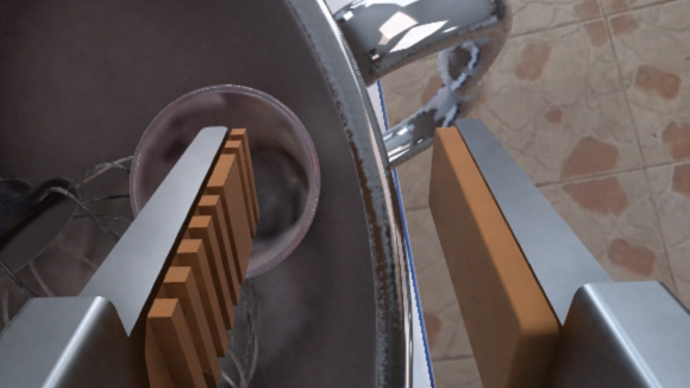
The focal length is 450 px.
### Between the point at x=317, y=287 and the point at x=250, y=262, what's closest to the camera?
point at x=250, y=262

### At what distance from the camera does the point at x=131, y=342 appear in millimeters? Digits only.
36

### How much farther from the camera is the point at x=565, y=111 than the point at x=322, y=376 in millimeters? Digits only.
754

### Range to the point at x=436, y=371 in millimeters? Digits only.
960

### What's the camera's distance to the point at x=295, y=112 in millimeters? Digits only.
207

